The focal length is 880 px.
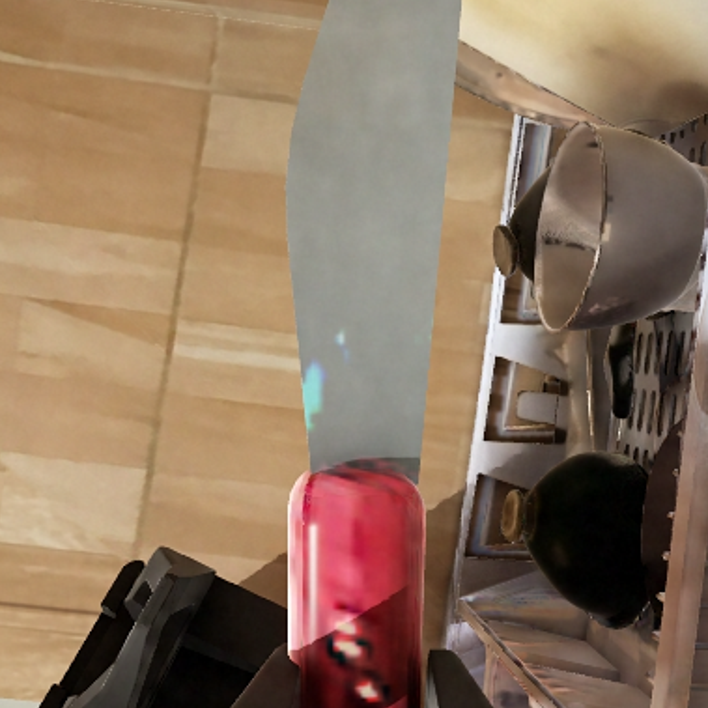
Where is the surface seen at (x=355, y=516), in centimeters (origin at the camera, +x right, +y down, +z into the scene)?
(0.0, 1.7, 9.3)

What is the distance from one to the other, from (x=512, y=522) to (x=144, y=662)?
42.1 cm

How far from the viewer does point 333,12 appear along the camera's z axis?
9.1 cm

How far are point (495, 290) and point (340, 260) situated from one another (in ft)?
2.051

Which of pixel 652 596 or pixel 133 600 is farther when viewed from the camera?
pixel 652 596

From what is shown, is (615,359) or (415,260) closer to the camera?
(415,260)

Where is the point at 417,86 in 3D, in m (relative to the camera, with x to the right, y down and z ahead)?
(0.007, -0.028, 0.093)

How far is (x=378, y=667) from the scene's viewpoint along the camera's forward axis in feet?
0.313

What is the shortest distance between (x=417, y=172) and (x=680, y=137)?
1.922ft

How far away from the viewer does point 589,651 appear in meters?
0.653

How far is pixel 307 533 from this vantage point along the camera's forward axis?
9.3 cm

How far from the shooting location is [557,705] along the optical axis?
466 mm

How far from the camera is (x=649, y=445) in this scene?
608 mm

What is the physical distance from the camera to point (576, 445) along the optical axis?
2.267 ft

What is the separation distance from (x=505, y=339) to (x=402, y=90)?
62.2 centimetres

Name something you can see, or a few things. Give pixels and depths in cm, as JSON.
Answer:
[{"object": "dark rounded container", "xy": [598, 574], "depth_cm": 56.3}, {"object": "tapered bowl", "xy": [641, 258], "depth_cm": 43.6}, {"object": "red handled utensil", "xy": [365, 499], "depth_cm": 9.4}]

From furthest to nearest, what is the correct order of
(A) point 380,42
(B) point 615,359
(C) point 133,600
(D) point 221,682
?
(B) point 615,359 → (D) point 221,682 → (C) point 133,600 → (A) point 380,42

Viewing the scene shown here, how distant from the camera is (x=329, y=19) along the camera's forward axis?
9.1 centimetres
